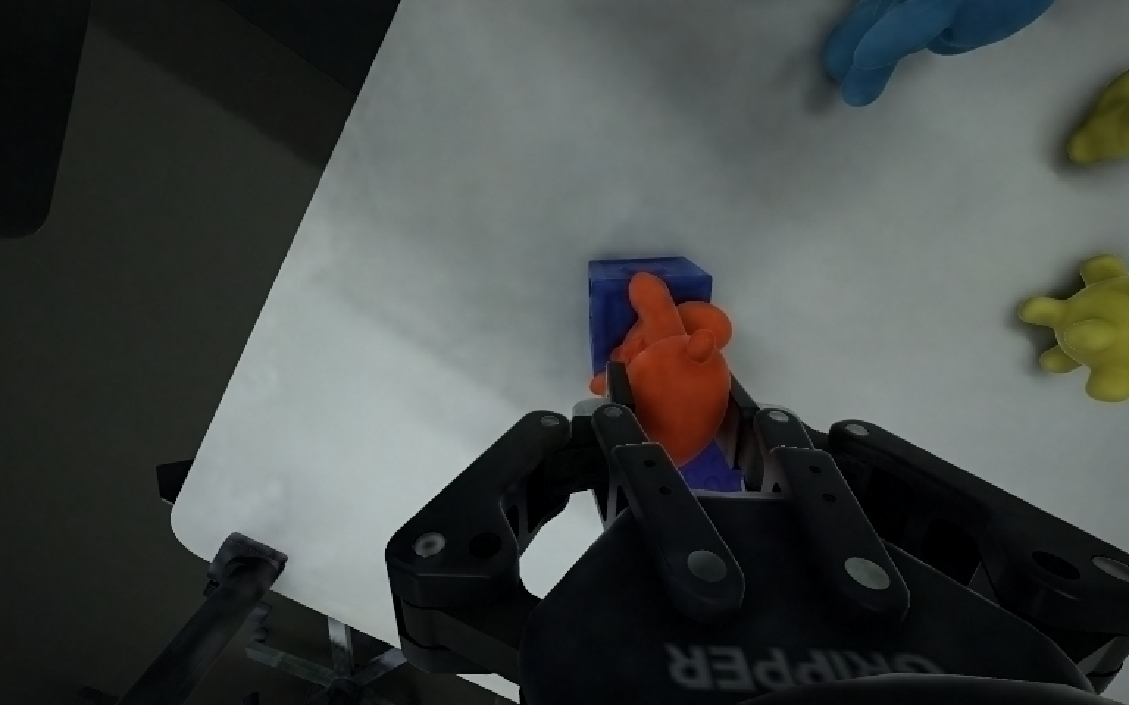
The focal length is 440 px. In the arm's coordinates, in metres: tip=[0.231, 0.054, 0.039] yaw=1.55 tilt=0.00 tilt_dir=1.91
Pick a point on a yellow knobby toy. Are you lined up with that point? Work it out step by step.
Yellow knobby toy: pixel (1094, 319)
Going straight down, the gripper lands at: (646, 345)
Offset right in the picture ~ 0.223 m
Offset up in the picture ~ 0.014 m
Picture right, in the arm's axes = (cos(yaw), sin(yaw)) = (cos(1.55), sin(1.55)) = (0.021, 1.000)
Picture up, in the arm's axes = (-sin(yaw), cos(yaw)) = (-1.000, 0.021)
Move = offset right * picture right + offset up * picture up = 0.223 * (0.021, 1.000) + 0.014 * (-1.000, 0.021) = (-0.009, 0.223) m
Target = tip + move = (0.231, 0.054) + (-0.009, 0.223) = (0.222, 0.277) m
Length of the move = sqrt((-0.009)**2 + 0.223**2) = 0.223 m
Lined up (within 0.02 m)? 0.223 >= 0.02, so no
